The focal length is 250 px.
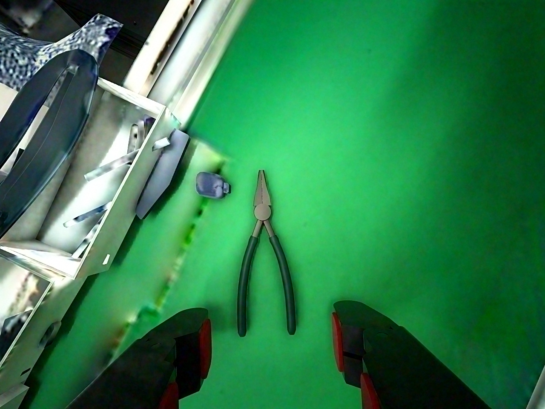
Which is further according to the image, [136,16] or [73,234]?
[136,16]

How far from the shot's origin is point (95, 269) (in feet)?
0.671

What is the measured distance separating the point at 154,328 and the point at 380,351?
14.3 cm

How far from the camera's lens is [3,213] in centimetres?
18.7

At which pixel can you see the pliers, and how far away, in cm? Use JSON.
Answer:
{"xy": [263, 208], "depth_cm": 22.8}

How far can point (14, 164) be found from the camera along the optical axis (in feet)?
0.657

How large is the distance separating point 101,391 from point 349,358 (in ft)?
0.446

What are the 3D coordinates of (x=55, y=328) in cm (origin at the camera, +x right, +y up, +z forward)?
(-18.7, -10.7, 21.2)

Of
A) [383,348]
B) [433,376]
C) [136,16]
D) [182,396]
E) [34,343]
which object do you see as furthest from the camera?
[136,16]

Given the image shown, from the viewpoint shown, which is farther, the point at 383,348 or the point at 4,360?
the point at 4,360

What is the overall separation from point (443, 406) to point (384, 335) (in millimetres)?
53

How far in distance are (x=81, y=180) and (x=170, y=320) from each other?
0.501ft

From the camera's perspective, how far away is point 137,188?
211 millimetres

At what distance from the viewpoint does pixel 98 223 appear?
212mm

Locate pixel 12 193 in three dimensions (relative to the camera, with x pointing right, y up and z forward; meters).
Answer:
(-0.199, 0.008, 0.188)

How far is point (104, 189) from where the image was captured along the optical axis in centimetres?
22.5

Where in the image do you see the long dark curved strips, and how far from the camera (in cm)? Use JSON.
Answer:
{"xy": [61, 116], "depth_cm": 19.1}

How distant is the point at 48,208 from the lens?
0.223 m

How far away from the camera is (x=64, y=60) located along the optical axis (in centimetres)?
22.3
